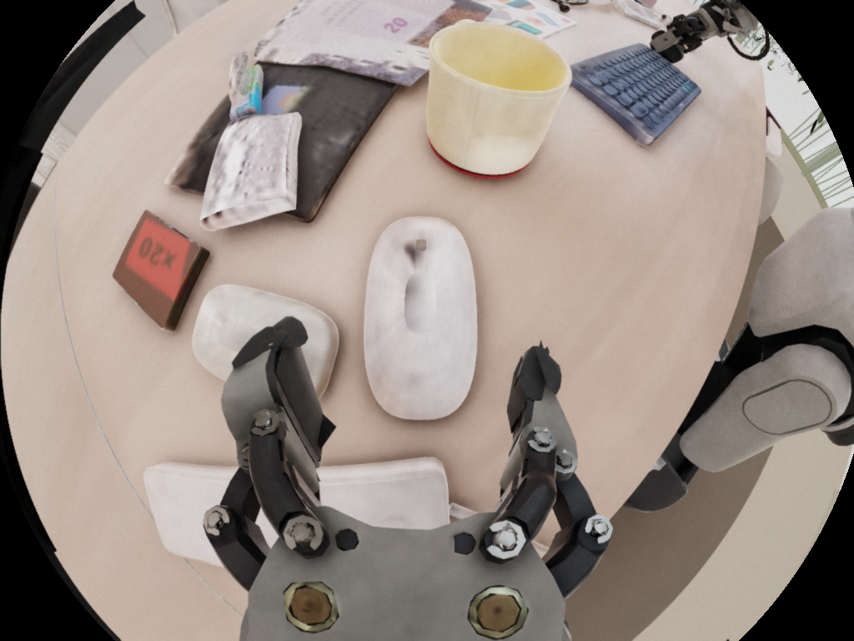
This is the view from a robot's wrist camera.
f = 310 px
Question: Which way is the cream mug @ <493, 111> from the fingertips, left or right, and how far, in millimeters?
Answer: right 44

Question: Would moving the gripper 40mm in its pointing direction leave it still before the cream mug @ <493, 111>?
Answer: Yes.

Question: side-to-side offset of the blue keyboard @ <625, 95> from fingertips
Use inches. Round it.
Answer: right 9

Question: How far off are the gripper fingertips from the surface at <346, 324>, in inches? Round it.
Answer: 3

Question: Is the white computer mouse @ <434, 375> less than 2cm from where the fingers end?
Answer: No.

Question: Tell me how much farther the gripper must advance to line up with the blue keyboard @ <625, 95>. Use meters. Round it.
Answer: 0.23

